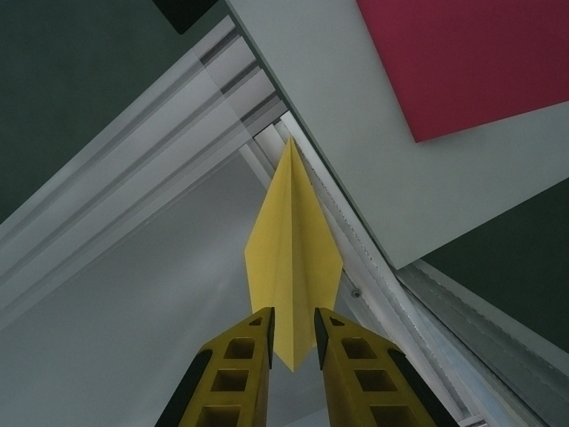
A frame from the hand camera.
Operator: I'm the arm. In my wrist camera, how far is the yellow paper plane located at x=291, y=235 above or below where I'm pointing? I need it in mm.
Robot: 9 millimeters up
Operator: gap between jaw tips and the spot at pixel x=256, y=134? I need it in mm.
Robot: 150 millimeters
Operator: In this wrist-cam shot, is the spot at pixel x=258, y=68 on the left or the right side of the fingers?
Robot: left
